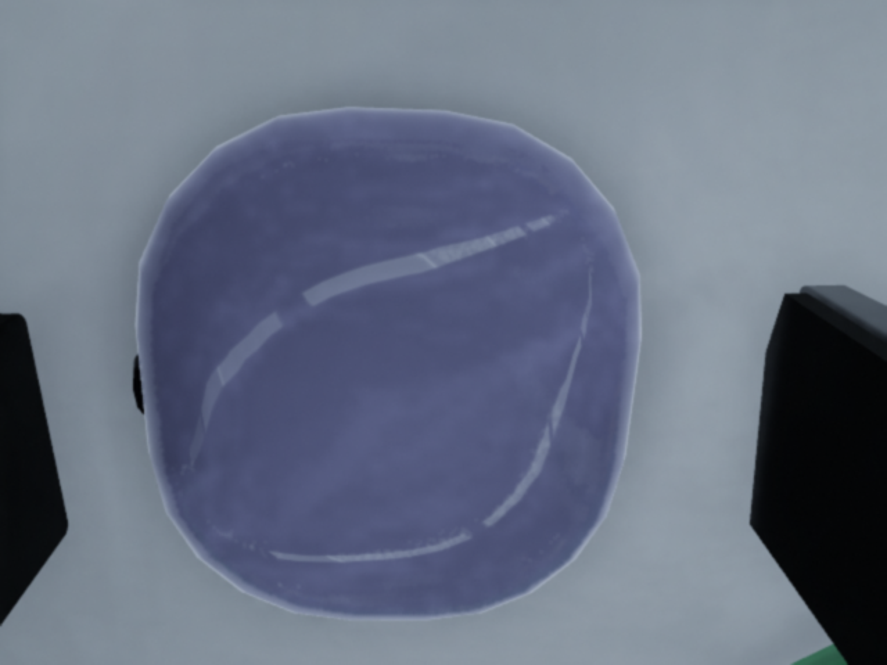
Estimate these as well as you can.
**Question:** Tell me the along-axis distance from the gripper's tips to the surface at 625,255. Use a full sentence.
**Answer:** The axial distance from the jaws to the surface at 625,255 is 0.5 centimetres.

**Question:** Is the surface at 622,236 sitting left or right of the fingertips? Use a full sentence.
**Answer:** To grasp the surface at 622,236, the jaws have to slide right.

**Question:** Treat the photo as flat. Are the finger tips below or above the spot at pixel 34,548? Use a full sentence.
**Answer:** The finger tips appear above the spot at pixel 34,548 in the photo.

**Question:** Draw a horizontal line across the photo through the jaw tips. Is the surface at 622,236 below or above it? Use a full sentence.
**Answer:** In the photo, the surface at 622,236 is above the jaw tips.

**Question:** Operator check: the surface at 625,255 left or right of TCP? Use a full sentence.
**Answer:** To center on the surface at 625,255, the arm must translate right.

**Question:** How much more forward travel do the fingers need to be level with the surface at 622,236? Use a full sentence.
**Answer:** The forward distance from the fingertips along the gripper's pointing direction to the surface at 622,236 is 0.6 centimetres.

